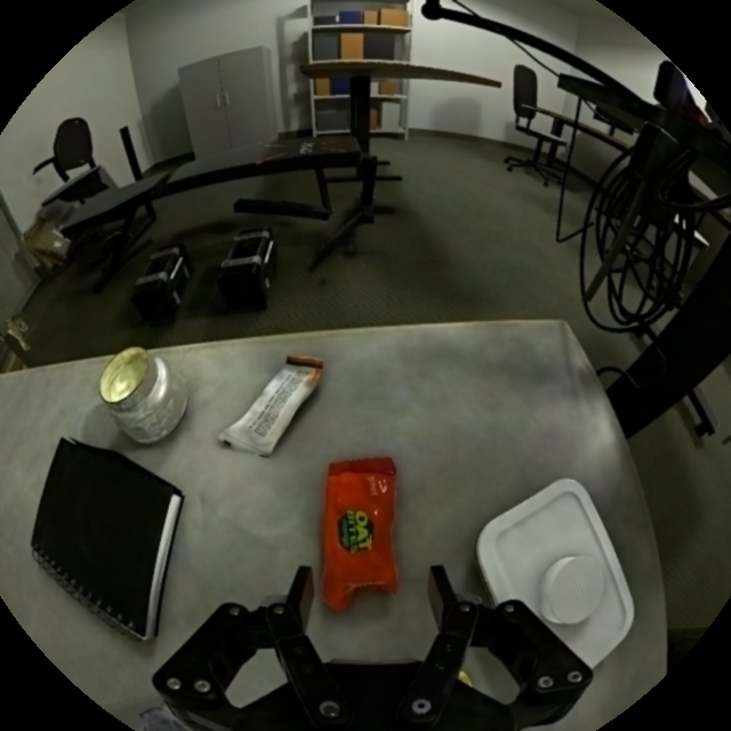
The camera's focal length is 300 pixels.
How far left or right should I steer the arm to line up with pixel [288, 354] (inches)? left: 3.1 in
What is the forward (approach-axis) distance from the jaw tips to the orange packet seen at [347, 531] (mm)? 32 mm
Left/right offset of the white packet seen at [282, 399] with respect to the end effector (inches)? left: 2.8 in
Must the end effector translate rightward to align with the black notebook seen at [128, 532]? no
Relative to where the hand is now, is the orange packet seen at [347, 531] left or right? left
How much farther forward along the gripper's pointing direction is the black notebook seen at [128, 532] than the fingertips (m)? 0.015 m
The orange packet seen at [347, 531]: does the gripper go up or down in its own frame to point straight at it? up
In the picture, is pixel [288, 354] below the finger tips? no
